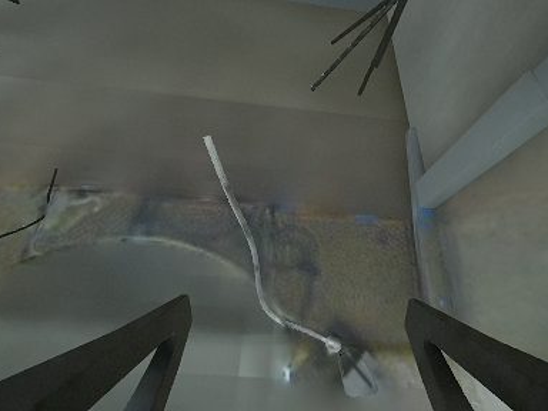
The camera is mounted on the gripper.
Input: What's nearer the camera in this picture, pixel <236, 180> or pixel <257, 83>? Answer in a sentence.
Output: Pixel <236, 180> sits closer.
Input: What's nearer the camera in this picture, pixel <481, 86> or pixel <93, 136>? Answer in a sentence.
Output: Pixel <481, 86> sits closer.
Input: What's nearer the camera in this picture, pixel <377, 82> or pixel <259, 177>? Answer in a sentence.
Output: Pixel <259, 177> sits closer.
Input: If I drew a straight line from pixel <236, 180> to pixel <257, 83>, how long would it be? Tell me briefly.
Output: Close to 41.4 centimeters.
